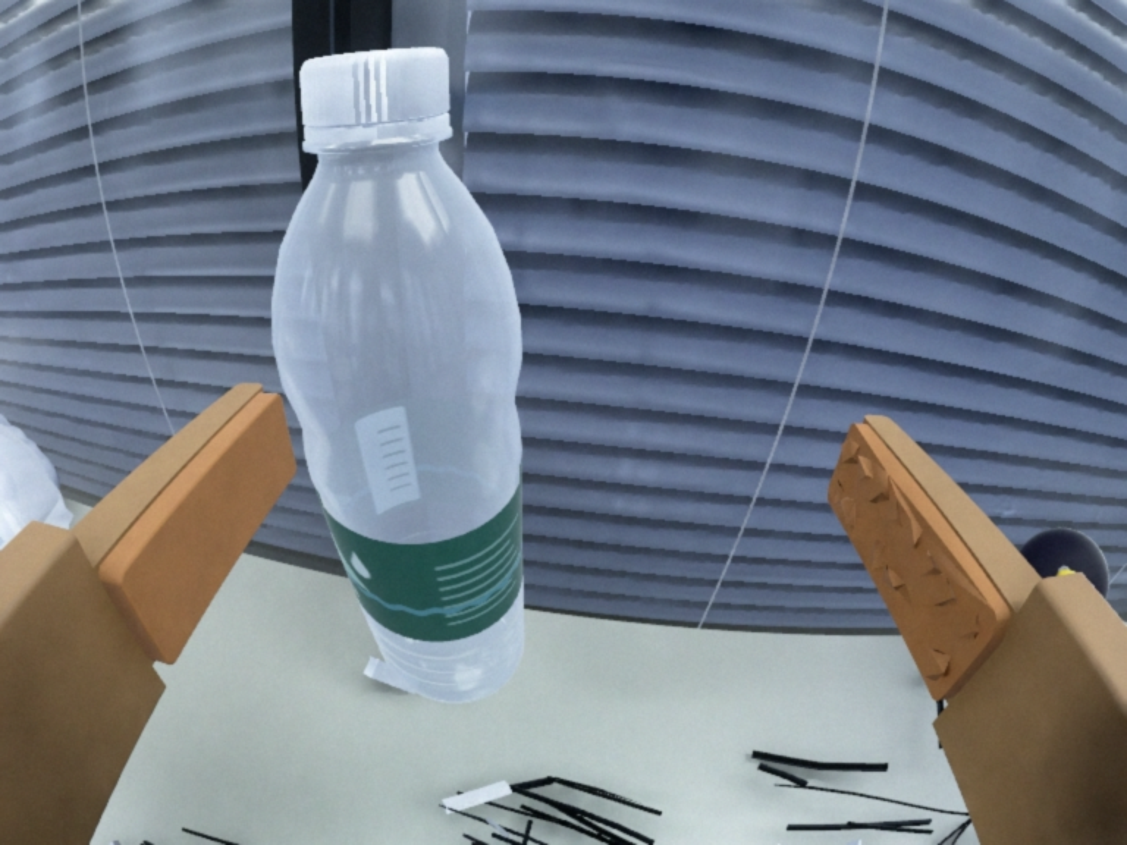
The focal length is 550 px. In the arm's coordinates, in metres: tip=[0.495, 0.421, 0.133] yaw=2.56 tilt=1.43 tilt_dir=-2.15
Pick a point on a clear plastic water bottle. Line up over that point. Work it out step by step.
Clear plastic water bottle: at (426, 489)
Spot straight below the gripper: (534, 795)
Error right in the picture ~ -0.030 m
Error up in the picture ~ 0.039 m
Picture right, in the arm's axes = (cos(yaw), sin(yaw)) = (cos(2.56), sin(2.56)) = (-0.836, 0.549)
Picture up, in the arm's axes = (-sin(yaw), cos(yaw)) = (-0.549, -0.836)
Move = error right * picture right + error up * picture up = -0.030 * (-0.836, 0.549) + 0.039 * (-0.549, -0.836) = (0.004, -0.049) m
New position = tip + move = (0.495, 0.421) + (0.004, -0.049) = (0.499, 0.372) m
Distance to move = sqrt(0.004**2 + (-0.049)**2) = 0.049 m
Lined up already (within 0.02 m)? 0.049 >= 0.02, so no
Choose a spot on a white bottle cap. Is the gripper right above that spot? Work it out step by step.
White bottle cap: at (349, 101)
Spot straight below the gripper: (534, 795)
Error right in the picture ~ -0.042 m
Error up in the picture ~ 0.050 m
Picture right, in the arm's axes = (cos(yaw), sin(yaw)) = (cos(2.56), sin(2.56)) = (-0.836, 0.549)
Picture up, in the arm's axes = (-sin(yaw), cos(yaw)) = (-0.549, -0.836)
Move = error right * picture right + error up * picture up = -0.042 * (-0.836, 0.549) + 0.050 * (-0.549, -0.836) = (0.008, -0.065) m
New position = tip + move = (0.495, 0.421) + (0.008, -0.065) = (0.503, 0.356) m
Distance to move = sqrt(0.008**2 + (-0.065)**2) = 0.065 m
Lined up (within 0.02 m)? 0.065 >= 0.02, so no
